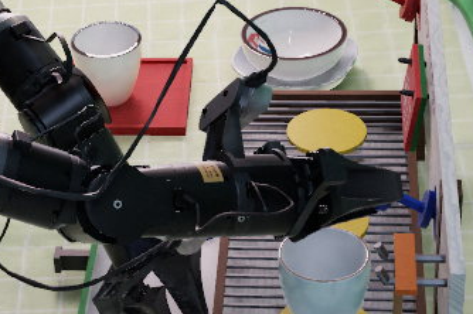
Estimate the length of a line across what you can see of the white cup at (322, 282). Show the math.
Actual size ≈ 6.8 cm
Endpoints: (280, 282), (368, 282)
Apparent size = 368 - 280 = 88 px
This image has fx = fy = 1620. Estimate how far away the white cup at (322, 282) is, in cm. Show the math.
Distance = focal length * actual size / apparent size = 1620 * 6.8 / 88 = 125.2 cm
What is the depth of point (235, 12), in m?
1.126
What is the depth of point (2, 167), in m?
1.117
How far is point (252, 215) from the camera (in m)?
1.133
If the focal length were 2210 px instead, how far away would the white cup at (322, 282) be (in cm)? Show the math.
Distance = focal length * actual size / apparent size = 2210 * 6.8 / 88 = 170.8 cm
